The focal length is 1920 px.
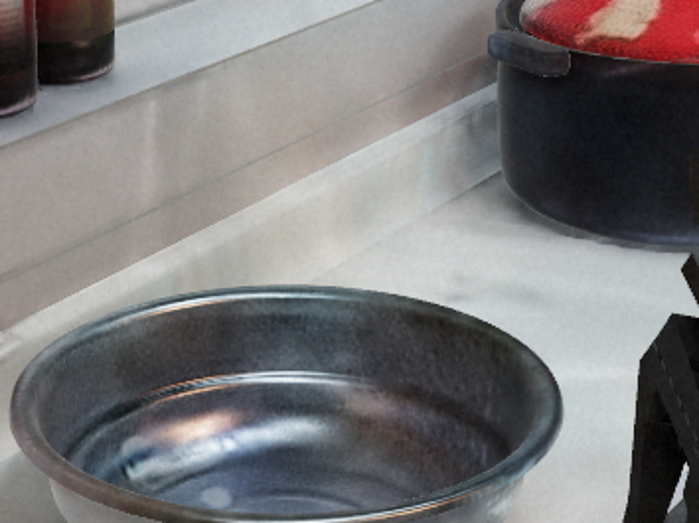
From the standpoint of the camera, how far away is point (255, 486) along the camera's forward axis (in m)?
0.876

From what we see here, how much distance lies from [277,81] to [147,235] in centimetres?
13.7

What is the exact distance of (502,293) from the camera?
1096 mm

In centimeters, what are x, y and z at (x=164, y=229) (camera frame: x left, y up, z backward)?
(9.9, 1.7, -102.5)

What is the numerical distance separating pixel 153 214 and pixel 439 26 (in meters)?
0.312

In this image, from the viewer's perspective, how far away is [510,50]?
114.5 cm

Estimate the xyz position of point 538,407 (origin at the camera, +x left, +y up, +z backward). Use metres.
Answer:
(-0.077, -0.060, -0.794)

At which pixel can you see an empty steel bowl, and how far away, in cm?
(135, 417), 87.6 cm

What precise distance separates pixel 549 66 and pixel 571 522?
0.356m

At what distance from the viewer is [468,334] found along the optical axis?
86.7 cm

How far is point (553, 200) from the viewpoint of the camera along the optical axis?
1180 mm

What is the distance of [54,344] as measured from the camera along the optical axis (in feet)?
2.758

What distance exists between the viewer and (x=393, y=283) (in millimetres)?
1109

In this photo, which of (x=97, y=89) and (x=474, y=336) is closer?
(x=474, y=336)

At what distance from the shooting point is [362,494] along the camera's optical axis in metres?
0.870
